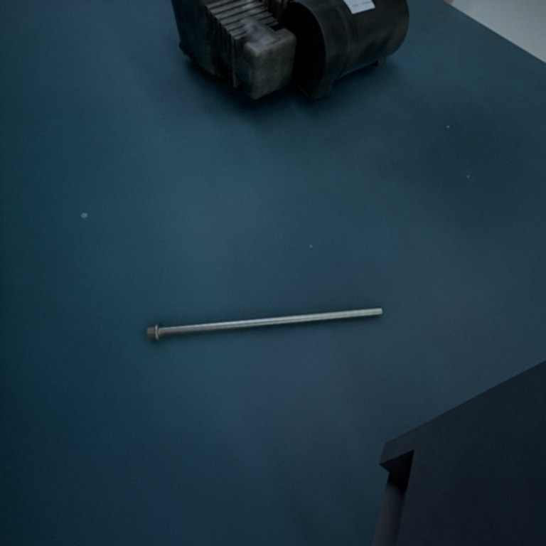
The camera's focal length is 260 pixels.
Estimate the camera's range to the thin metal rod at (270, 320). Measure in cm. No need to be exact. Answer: 17
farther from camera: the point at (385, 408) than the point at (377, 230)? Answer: Nope
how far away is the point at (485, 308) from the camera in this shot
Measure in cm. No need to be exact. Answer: 19
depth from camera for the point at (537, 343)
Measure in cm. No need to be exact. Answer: 18
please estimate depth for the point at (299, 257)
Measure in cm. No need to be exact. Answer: 20
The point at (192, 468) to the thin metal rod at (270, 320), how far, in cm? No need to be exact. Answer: 9
